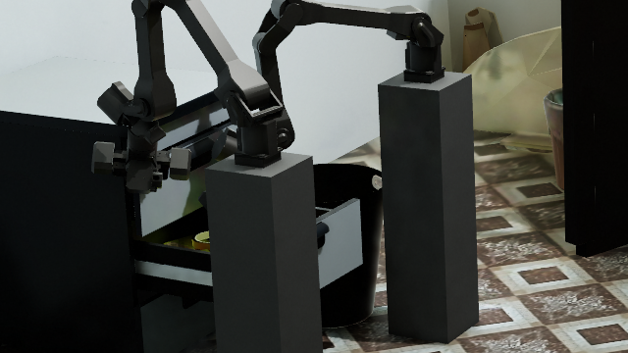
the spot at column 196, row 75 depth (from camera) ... 4.45 metres
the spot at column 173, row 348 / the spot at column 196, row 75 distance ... 0.57 metres
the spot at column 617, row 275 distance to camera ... 4.73 metres
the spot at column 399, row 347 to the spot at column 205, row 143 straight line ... 0.58 metres
